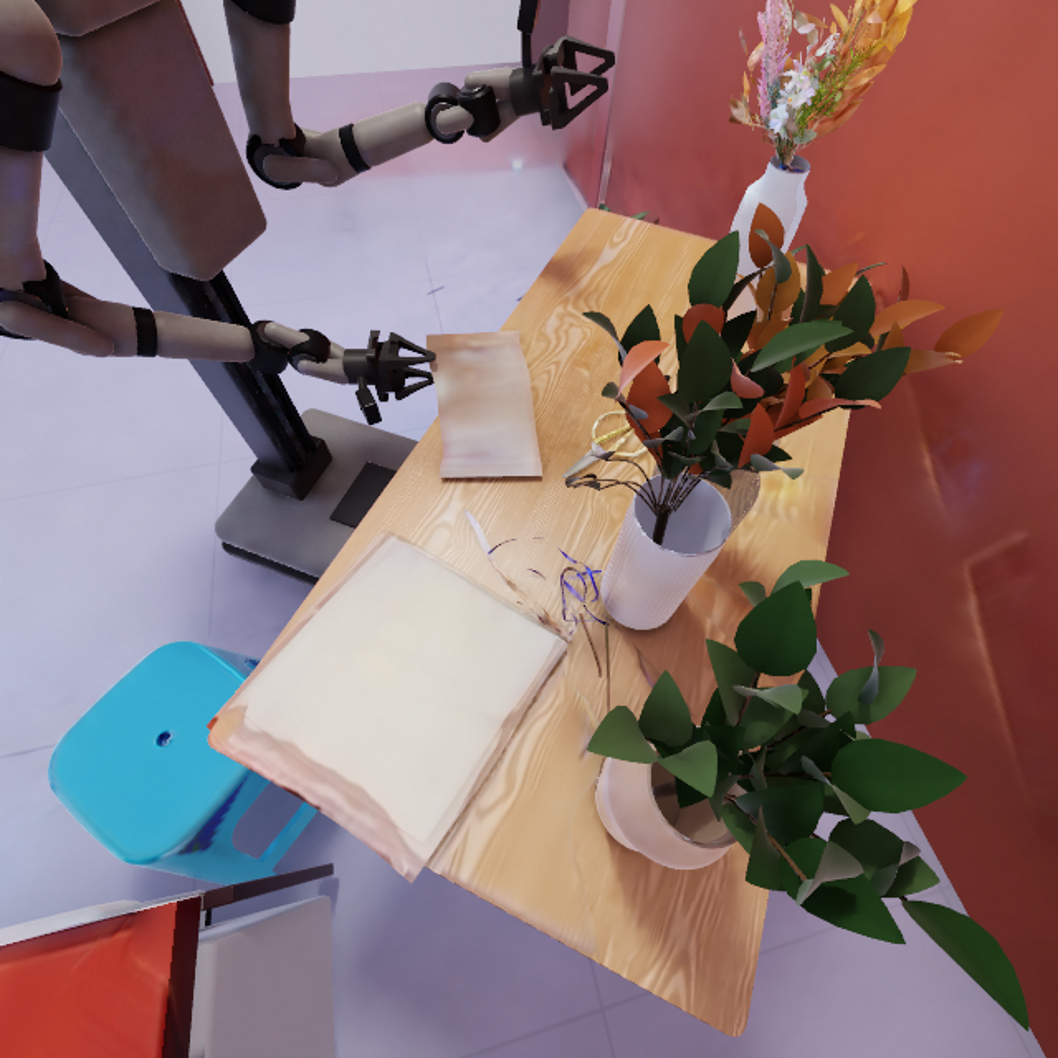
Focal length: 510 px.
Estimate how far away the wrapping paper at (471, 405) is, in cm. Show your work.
Real span: about 14.9 cm
Edge pixels: (438, 409), (531, 400)
Apparent span = sqrt((531 - 438)^2 + (409 - 400)^2) = 93 px
Depth = focal length * real span / apparent span = 510 * 14.9 / 93 = 81.7 cm
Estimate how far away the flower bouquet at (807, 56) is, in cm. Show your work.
Real span: about 15.7 cm
Edge pixels: (758, 23), (862, 94)
Apparent span = sqrt((862 - 758)^2 + (94 - 23)^2) = 126 px
Depth = focal length * real span / apparent span = 510 * 15.7 / 126 = 63.5 cm
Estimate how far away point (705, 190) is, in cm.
149.3
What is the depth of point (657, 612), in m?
0.578
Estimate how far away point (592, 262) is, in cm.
101.3
